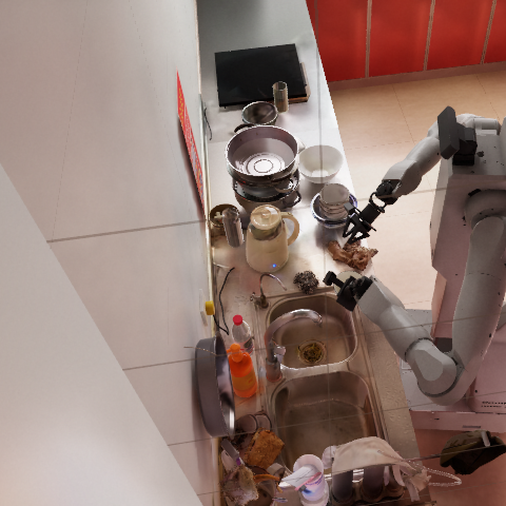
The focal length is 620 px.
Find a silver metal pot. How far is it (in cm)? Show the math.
Pixel: (270, 153)
Edges: (225, 149), (296, 158)
Size in the image = sqrt((296 - 225)**2 + (158 - 149)**2) = 72 px
Real size ~ 26.8 cm
Depth = focal length * real size / size in the image = 620 * 26.8 / 72 = 230.8 cm
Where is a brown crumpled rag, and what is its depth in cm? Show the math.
Pixel: (362, 256)
Edges: (329, 242), (369, 260)
Size in the image = sqrt((369 - 329)**2 + (260 - 242)**2) = 44 px
Real size ~ 17.1 cm
Depth = focal length * real size / size in the image = 620 * 17.1 / 44 = 241.0 cm
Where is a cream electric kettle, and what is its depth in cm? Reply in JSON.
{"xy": [271, 234], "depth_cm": 218.7}
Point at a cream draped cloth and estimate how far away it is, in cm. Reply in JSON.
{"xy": [355, 453], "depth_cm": 154.3}
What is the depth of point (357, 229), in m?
2.152
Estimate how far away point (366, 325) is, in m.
2.170
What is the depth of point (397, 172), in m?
2.183
